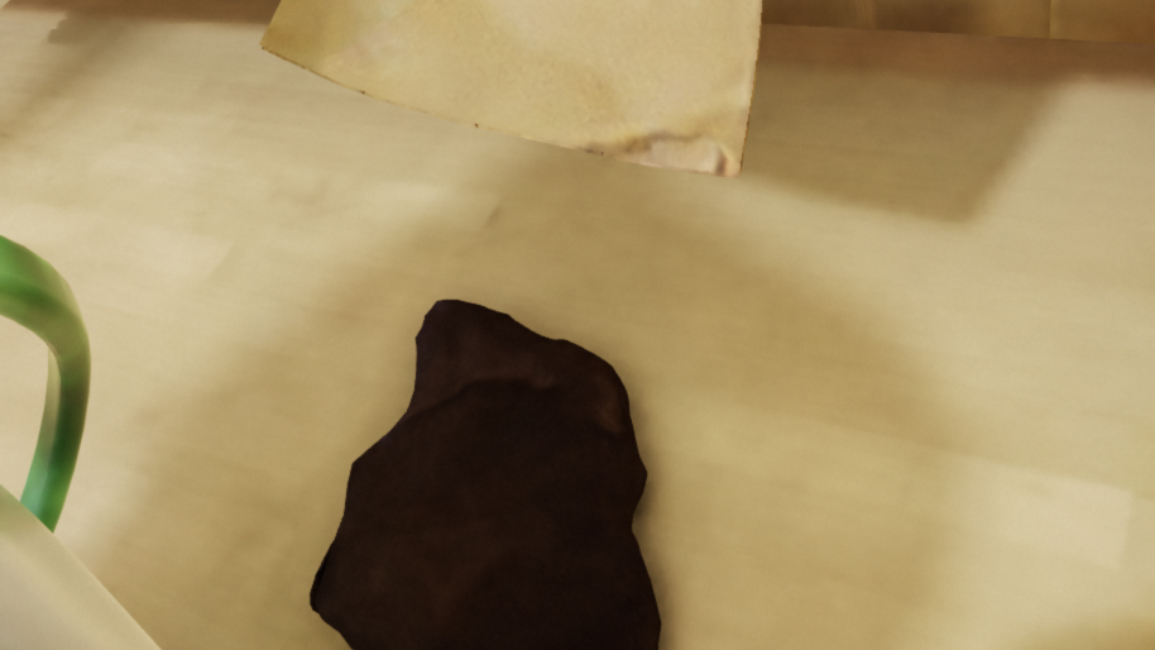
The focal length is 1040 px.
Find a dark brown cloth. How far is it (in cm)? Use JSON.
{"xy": [506, 533], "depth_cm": 28.7}
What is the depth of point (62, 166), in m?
0.53
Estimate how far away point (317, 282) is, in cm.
42.4
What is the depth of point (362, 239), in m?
0.43
